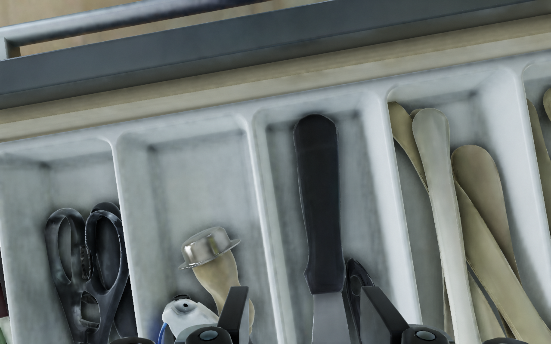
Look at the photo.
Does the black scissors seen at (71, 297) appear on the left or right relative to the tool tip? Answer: Left
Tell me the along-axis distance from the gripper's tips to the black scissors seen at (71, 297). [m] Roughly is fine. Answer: 0.14 m
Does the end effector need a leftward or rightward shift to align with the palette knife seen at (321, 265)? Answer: Right
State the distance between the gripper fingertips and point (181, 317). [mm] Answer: 146 mm
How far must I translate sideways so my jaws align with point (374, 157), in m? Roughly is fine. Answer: Right: 0.06 m
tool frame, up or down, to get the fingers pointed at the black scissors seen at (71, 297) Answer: Down
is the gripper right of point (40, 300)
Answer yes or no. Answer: Yes
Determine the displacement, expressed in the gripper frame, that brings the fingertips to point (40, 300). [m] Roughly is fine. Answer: Left: 0.19 m, then down: 0.05 m, then forward: 0.13 m
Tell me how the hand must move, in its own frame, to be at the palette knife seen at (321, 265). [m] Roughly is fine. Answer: Right: 0.02 m, then down: 0.02 m, then forward: 0.11 m
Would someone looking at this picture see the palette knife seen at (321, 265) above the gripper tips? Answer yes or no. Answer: Yes
